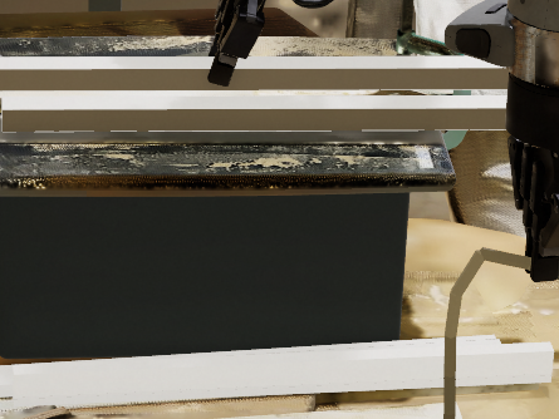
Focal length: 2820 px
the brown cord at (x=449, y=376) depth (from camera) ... 224 centimeters
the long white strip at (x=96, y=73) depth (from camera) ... 277 centimeters
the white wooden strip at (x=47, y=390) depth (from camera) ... 281 centimeters
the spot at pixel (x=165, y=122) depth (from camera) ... 287 centimeters
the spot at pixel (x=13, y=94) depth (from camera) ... 289 centimeters
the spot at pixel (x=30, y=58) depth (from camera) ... 278 centimeters
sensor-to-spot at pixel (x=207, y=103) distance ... 287 centimeters
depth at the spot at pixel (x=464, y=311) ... 304 centimeters
